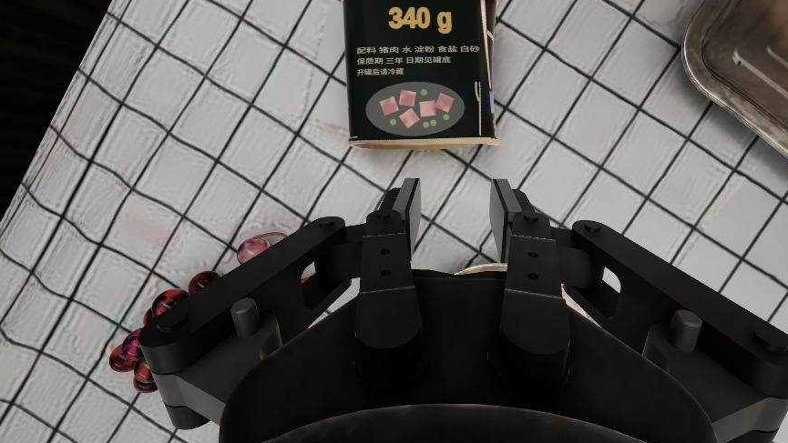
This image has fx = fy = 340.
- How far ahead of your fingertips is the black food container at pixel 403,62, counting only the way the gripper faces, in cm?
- 5.5 centimetres.
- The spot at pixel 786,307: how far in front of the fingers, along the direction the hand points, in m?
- 0.053 metres.
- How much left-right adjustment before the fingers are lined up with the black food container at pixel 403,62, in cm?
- Left 3.0 centimetres.
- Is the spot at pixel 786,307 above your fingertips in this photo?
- No.
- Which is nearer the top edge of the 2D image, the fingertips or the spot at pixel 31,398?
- The fingertips.
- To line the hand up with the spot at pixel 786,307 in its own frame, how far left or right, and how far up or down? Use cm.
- Right 22.7 centimetres / down 9.8 centimetres.
